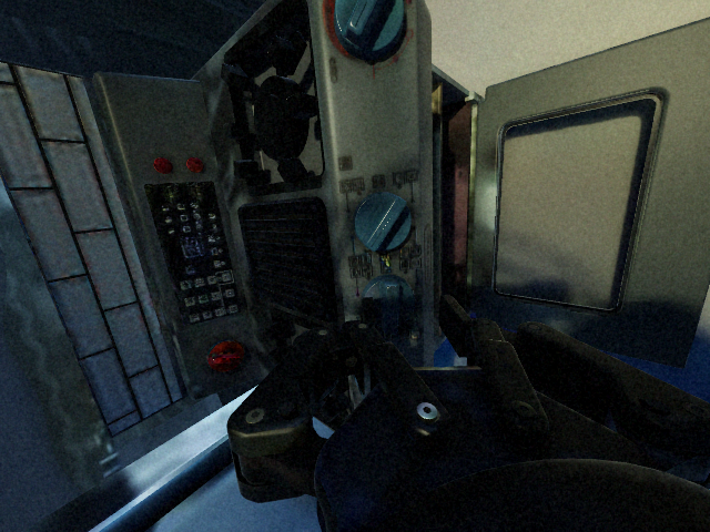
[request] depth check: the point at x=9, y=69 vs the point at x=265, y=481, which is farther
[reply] the point at x=9, y=69
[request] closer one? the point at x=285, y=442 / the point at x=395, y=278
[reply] the point at x=285, y=442
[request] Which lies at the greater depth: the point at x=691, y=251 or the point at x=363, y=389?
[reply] the point at x=691, y=251
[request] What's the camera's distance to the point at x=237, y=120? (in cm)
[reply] 23.3 cm
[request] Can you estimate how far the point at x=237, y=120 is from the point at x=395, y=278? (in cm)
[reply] 20.1 cm
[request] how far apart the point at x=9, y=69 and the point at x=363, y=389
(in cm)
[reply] 35.8 cm
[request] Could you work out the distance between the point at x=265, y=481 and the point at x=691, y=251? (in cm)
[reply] 45.5 cm
